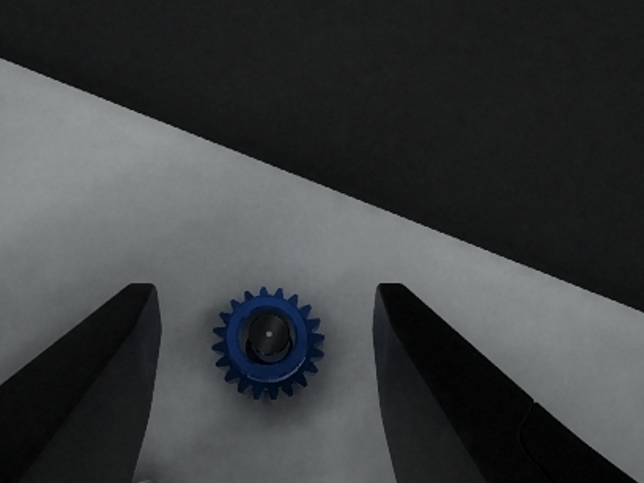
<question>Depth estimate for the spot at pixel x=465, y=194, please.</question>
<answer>15.0 centimetres.</answer>
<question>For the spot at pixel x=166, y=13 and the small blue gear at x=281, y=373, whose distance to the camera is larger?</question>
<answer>The spot at pixel x=166, y=13.</answer>
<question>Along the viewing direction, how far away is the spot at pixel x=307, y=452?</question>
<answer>12.5 centimetres.</answer>
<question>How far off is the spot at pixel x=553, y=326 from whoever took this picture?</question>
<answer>13.5 centimetres.</answer>
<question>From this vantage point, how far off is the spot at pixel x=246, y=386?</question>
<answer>11.7 centimetres.</answer>
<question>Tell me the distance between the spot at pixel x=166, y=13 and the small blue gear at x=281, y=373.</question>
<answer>10.3 centimetres.</answer>
